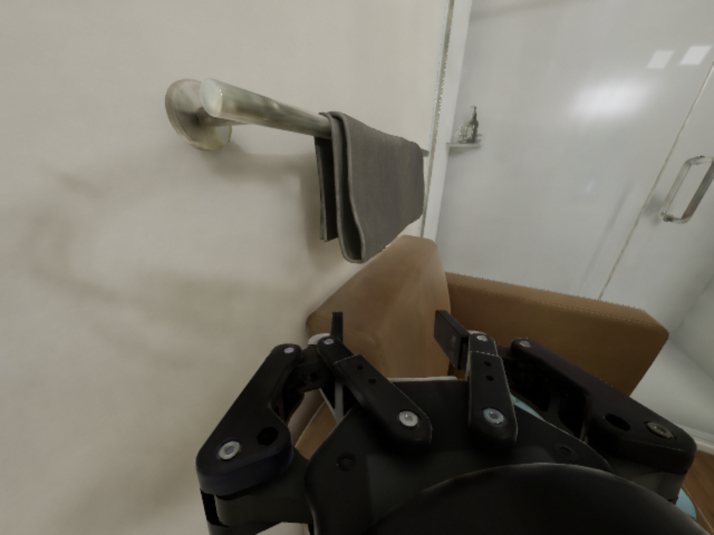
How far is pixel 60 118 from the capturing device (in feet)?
0.43

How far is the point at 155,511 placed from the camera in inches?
8.67

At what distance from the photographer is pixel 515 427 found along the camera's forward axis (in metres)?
0.07

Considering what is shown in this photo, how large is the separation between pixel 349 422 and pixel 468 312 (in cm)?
87.0

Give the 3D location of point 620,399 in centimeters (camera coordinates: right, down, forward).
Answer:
(9.1, 4.5, 8.1)

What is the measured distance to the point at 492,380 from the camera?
0.281 ft

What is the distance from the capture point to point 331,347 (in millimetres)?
111

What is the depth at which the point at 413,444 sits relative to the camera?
63 millimetres

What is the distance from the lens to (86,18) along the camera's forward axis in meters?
0.13

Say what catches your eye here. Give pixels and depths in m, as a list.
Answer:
- dark grey towel [354, 190]: 0.256 m

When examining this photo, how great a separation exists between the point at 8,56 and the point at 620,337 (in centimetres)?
111.5

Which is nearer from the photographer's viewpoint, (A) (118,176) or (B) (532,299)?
(A) (118,176)

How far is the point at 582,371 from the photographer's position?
95 millimetres

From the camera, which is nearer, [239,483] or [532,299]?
[239,483]

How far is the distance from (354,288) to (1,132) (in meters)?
0.40

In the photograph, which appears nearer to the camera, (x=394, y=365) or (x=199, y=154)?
(x=199, y=154)

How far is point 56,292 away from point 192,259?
3.12 inches

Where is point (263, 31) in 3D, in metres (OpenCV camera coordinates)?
(-0.091, -0.231, 0.231)
